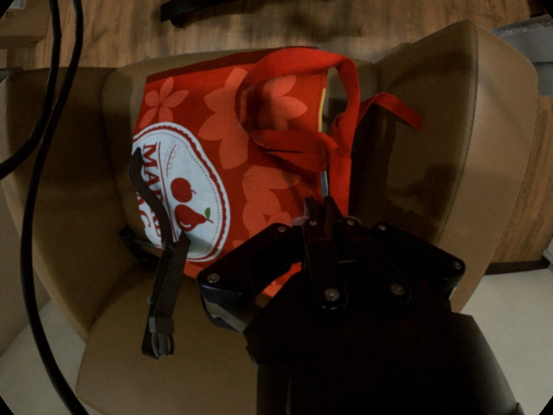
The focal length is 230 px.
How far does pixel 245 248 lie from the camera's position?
0.342 feet

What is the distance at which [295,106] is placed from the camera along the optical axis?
0.173 m

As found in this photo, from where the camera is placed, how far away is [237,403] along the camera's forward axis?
301 mm

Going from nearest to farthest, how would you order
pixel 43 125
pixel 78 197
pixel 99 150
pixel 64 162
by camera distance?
pixel 43 125
pixel 64 162
pixel 78 197
pixel 99 150

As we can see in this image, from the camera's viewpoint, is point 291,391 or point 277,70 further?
point 277,70

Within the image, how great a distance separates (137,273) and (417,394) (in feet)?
2.144

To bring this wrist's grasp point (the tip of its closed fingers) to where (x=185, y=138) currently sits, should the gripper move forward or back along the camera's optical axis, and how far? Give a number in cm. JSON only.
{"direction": "forward", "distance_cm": 2.1}

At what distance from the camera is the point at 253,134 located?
0.162m

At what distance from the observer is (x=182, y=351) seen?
14.28 inches

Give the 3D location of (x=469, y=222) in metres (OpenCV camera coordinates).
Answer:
(0.165, 0.013, 0.148)

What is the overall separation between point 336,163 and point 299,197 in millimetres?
43

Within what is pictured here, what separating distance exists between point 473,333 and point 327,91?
14.04 inches

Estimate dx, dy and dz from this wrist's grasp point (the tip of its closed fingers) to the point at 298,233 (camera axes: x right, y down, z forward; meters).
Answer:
(-0.018, 0.013, -0.044)

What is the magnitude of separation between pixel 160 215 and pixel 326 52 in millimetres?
210

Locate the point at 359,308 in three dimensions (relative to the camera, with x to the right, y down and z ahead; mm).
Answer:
(30, 36, 73)

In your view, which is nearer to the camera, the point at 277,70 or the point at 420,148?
the point at 277,70

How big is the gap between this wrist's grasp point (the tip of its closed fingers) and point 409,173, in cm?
12.7

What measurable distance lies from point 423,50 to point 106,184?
62.3 cm

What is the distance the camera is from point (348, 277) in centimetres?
8.9

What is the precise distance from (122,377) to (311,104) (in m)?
0.563

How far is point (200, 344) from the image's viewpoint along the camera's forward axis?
1.244 ft

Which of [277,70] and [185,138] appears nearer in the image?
[277,70]

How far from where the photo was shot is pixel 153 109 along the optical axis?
0.679 ft

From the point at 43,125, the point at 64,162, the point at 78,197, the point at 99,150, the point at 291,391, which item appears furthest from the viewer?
the point at 99,150

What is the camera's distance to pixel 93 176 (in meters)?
0.391

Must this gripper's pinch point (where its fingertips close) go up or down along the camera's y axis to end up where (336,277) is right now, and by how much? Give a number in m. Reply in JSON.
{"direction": "down", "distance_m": 0.024}

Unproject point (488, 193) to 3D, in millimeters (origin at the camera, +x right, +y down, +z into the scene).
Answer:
(178, -12, 135)
